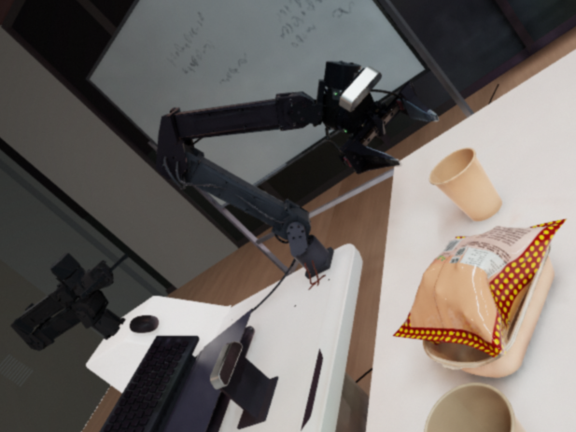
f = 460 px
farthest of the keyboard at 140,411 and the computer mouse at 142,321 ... computer mouse
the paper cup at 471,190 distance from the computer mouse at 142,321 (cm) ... 82
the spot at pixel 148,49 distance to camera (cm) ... 214
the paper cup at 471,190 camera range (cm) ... 66
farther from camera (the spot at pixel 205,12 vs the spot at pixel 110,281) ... spot at pixel 205,12
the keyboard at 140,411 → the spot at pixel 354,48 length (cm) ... 146
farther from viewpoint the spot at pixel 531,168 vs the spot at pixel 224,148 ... spot at pixel 224,148
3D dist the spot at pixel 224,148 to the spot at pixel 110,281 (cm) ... 135
